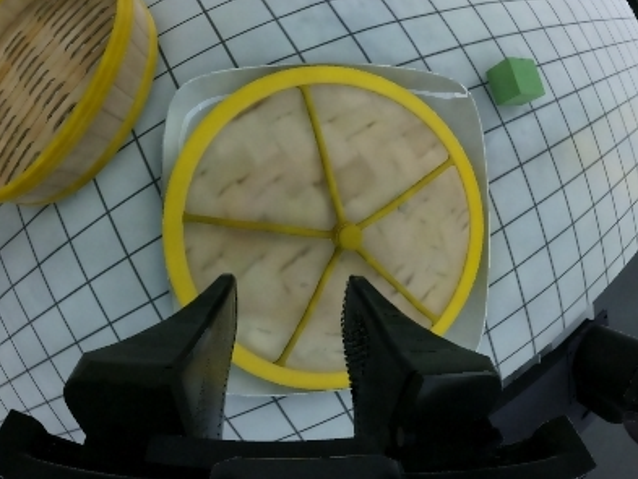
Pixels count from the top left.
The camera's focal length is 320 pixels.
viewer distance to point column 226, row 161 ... 18.0cm
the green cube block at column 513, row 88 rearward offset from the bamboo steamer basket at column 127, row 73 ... 3.8cm
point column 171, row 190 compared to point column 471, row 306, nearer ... Point column 171, row 190
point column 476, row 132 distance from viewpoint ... 21.2cm
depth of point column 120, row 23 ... 14.0cm
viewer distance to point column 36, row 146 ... 17.2cm
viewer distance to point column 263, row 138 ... 17.9cm
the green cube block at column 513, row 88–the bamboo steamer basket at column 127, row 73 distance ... 29.2cm
